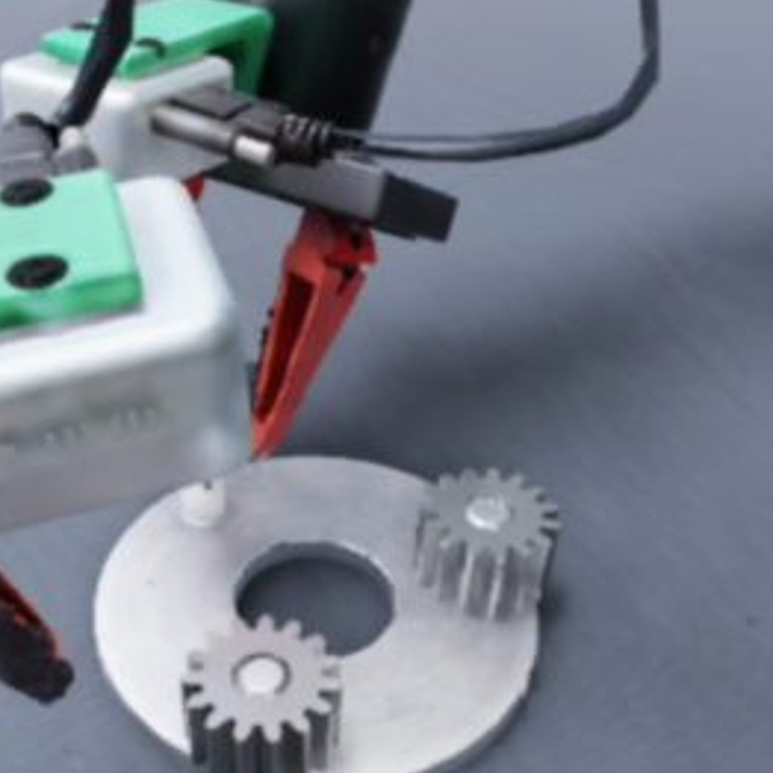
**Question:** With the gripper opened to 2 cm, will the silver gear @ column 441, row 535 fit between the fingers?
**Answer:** no

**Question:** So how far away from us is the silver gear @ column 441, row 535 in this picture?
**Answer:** 32.4 cm

